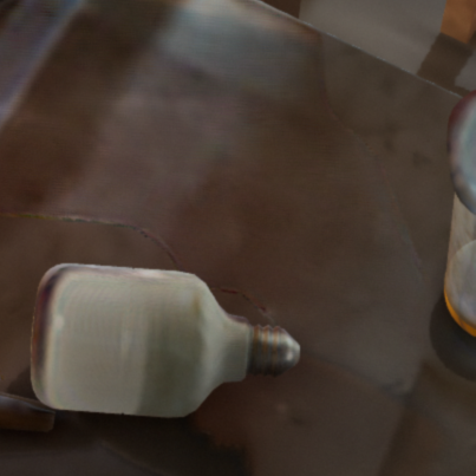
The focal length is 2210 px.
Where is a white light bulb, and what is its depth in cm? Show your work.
Position in the image: (119, 315)
Opposite edges: (32, 334), (299, 353)
Size in pixels = √((299 - 32)² + (353 - 334)²) = 268 px
Real size ≈ 13.5 cm
Depth = focal length · real size / size in pixels = 2210 · 13.5 / 268 = 111.3 cm
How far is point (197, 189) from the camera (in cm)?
120.7
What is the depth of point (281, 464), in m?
1.124
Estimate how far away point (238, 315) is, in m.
1.167
